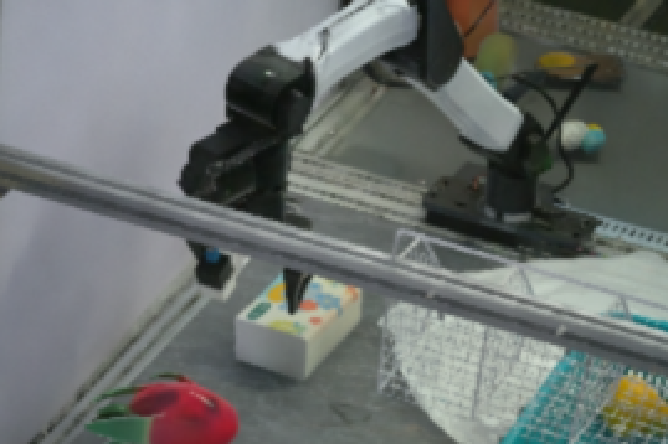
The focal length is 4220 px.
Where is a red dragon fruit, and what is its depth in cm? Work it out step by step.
Position in the image: (175, 435)
Edge pixels: (94, 412), (238, 430)
Size in the image = √((238 − 94)² + (430 − 412)²) = 145 px
Actual size ≈ 15.4 cm
Distance = focal length × actual size / size in the image = 4220 × 15.4 / 145 = 448.2 cm
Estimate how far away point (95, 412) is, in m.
4.433
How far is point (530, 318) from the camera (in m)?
4.017
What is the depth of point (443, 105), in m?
4.715
